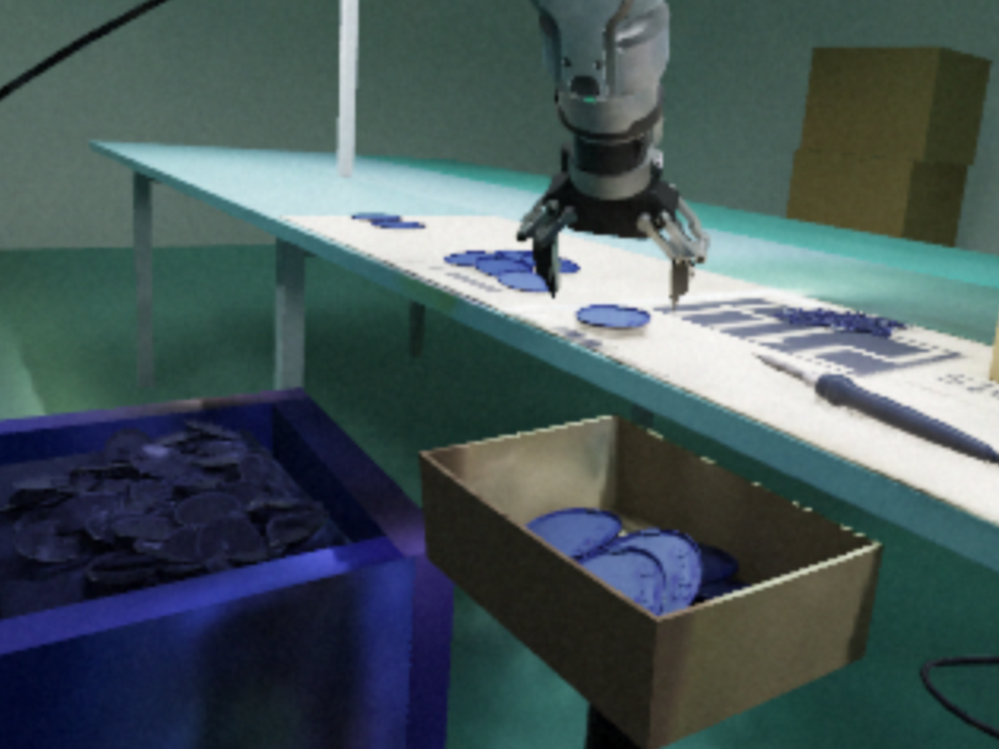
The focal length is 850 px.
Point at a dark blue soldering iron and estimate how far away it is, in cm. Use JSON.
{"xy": [845, 391], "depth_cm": 55.1}
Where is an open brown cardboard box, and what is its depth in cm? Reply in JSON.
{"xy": [645, 696], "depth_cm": 38.5}
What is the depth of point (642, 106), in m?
0.50
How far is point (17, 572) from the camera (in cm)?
88.7
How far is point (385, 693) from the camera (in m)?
0.95
